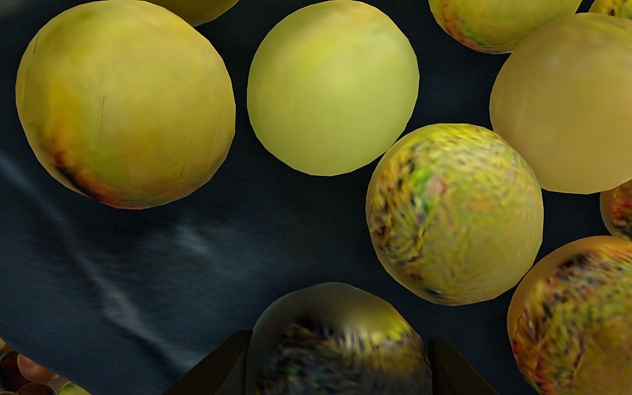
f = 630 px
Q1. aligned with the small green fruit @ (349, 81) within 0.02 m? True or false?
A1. false

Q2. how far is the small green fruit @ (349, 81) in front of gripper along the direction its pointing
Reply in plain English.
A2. The fingertips would come level with the small green fruit @ (349, 81) after a forward move of 0.010 m.

